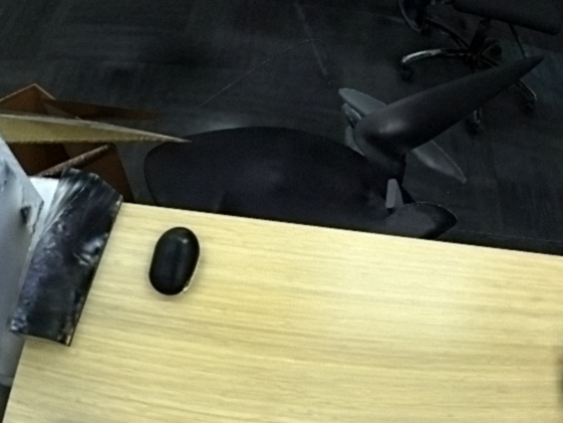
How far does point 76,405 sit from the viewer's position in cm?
51.0

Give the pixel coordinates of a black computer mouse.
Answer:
(172, 266)

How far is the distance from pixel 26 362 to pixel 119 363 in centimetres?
12.6

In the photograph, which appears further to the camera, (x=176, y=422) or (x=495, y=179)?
(x=495, y=179)

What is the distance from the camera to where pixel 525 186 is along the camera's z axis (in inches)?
67.98

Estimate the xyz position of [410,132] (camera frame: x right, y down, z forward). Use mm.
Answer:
(231, -138, 820)

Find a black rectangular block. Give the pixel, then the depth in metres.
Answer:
(86,218), 0.603 metres

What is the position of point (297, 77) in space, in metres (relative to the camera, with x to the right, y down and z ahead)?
(0.073, -0.535, 1.875)

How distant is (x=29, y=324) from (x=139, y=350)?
0.467 feet

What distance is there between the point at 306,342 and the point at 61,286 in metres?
0.32

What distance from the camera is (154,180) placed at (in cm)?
98.4

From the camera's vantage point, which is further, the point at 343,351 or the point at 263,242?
the point at 263,242

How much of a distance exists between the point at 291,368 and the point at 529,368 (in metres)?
0.34

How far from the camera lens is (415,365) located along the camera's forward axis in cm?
57.7

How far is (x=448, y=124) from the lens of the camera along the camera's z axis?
789mm

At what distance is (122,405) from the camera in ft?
1.70

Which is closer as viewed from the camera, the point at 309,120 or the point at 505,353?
the point at 505,353

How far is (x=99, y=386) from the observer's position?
526mm

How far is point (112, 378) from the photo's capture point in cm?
53.3
